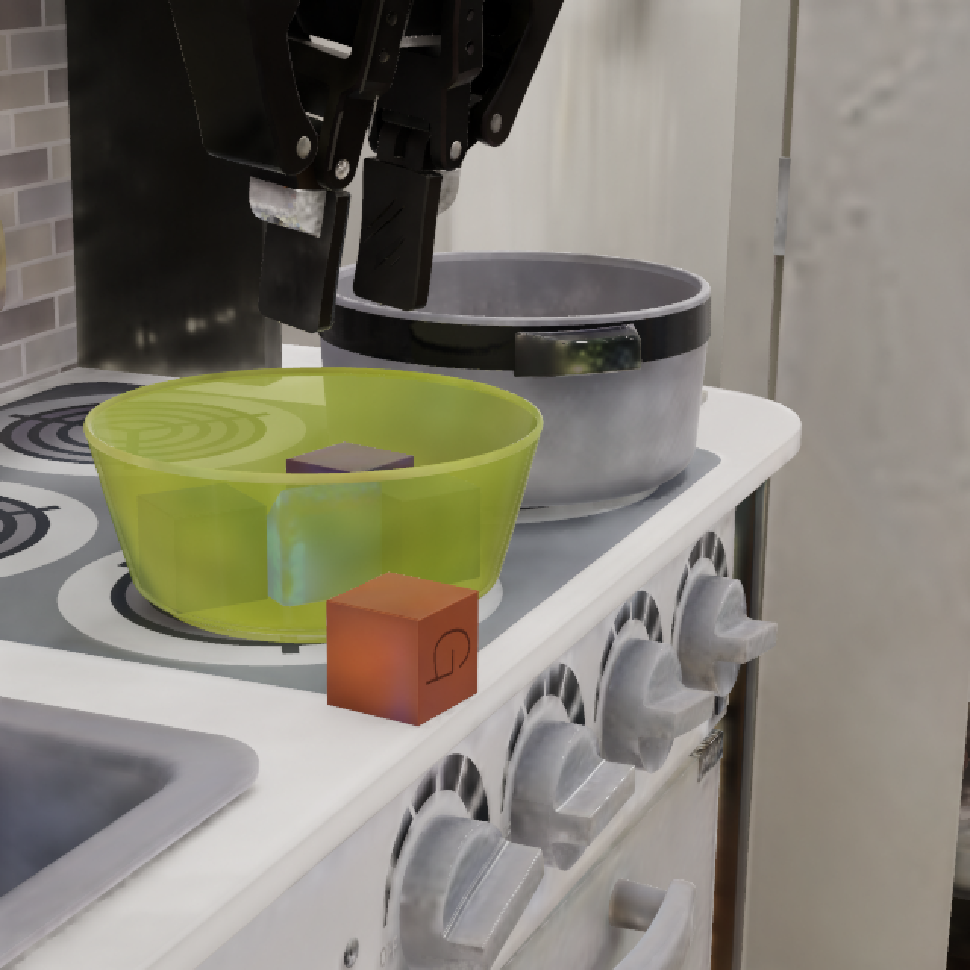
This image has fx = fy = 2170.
Compute the depth of the hob knob at pixel x=581, y=782 in camera coordinates. 593 millimeters
Does the orange cube fit in 65 millimeters of space side to side? yes
What distance is the orange cube from the camera at? 479 millimeters
